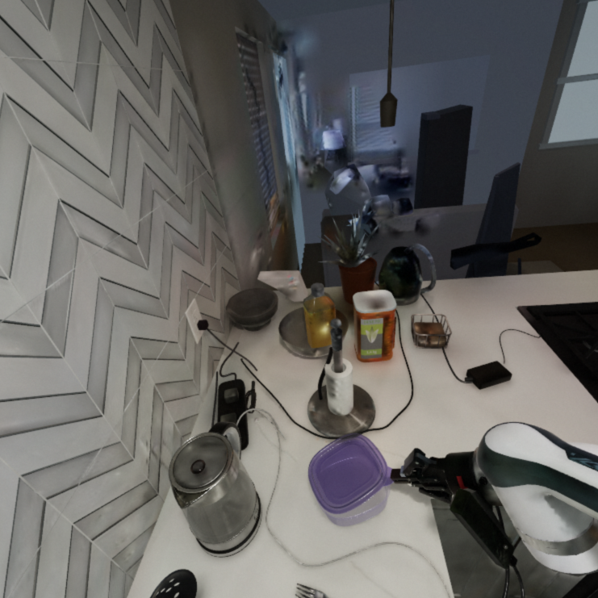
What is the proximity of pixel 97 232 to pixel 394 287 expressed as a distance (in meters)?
1.039

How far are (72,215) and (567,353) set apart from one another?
4.530 feet

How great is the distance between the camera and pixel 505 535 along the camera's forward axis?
0.514 m

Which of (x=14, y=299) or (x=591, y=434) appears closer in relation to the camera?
(x=14, y=299)

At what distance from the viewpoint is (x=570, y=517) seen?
1.242 ft

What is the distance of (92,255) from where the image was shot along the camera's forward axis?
1.963ft

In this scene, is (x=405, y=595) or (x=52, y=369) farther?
(x=405, y=595)

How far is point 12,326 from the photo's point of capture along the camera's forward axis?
448 millimetres

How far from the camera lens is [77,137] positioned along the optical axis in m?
0.577

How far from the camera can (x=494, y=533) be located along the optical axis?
1.640 ft

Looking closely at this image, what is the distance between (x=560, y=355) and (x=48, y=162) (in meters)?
1.397

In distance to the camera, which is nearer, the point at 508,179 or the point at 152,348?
the point at 152,348

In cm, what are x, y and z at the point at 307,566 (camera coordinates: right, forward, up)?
(1.6, 64.9, -53.9)

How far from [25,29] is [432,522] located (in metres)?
1.151

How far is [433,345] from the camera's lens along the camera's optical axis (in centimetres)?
112.7

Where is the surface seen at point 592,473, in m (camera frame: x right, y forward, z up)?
(0.305, 0.337, -0.181)

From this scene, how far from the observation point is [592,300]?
4.102 feet
